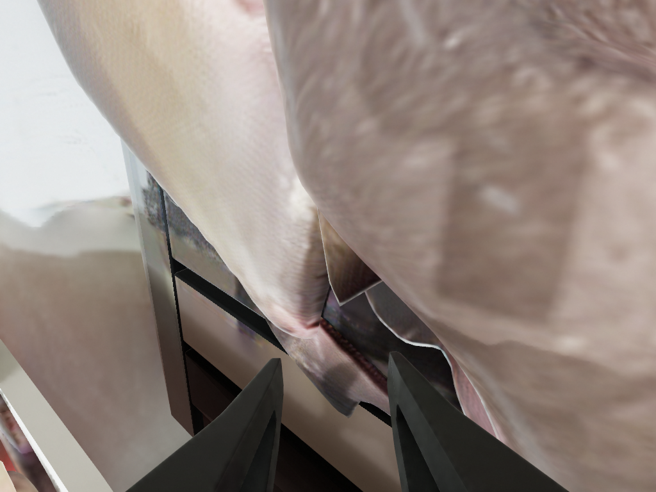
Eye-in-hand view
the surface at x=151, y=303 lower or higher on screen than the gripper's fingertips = Higher.
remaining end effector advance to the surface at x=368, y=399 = 5.1 centimeters.
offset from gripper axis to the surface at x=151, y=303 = Left by 17.5 centimeters, down by 10.8 centimeters.
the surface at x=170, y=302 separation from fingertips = 24.4 centimeters.
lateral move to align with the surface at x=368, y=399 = Right by 1.9 centimeters.
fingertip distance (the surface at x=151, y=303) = 28.5 centimeters.
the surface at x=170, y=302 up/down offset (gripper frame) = Down by 9.1 centimeters.
